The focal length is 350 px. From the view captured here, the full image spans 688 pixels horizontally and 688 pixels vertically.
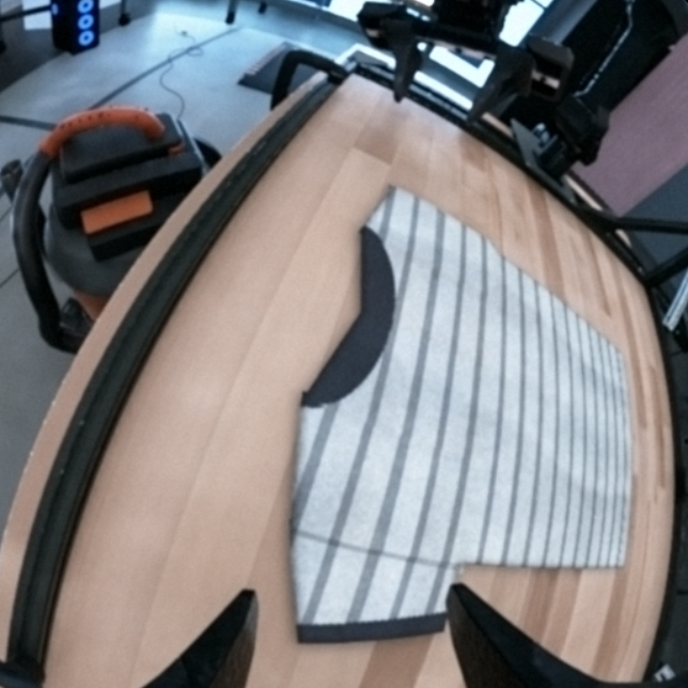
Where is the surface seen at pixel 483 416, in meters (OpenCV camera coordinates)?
(0.106, 0.053, 0.246)

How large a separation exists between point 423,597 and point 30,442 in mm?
1015

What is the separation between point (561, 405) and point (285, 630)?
0.30 meters

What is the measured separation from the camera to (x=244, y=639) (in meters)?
0.07

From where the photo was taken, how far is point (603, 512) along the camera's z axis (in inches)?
10.37

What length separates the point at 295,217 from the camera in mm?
260

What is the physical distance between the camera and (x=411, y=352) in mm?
242

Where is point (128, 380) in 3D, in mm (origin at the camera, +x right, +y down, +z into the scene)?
(-111, 18, 156)

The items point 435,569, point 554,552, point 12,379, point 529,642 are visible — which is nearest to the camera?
point 529,642

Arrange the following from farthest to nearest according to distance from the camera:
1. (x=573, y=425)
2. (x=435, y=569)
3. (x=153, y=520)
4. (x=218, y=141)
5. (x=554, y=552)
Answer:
(x=218, y=141), (x=573, y=425), (x=554, y=552), (x=435, y=569), (x=153, y=520)

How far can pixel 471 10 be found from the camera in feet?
0.58

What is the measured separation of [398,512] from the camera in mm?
193

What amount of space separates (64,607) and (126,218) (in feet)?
1.87

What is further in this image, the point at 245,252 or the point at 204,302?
the point at 245,252

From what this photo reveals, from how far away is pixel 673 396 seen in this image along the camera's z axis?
0.43 metres

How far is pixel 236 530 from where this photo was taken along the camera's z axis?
0.531 feet

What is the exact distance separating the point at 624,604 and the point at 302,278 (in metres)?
0.52

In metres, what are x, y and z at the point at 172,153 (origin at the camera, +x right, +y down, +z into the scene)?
(-0.314, -0.359, 0.529)

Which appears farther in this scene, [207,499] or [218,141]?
[218,141]

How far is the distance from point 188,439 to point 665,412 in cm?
69.4

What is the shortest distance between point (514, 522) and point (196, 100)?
2.00 metres

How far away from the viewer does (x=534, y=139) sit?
21.83 inches

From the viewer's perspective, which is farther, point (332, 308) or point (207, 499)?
point (332, 308)
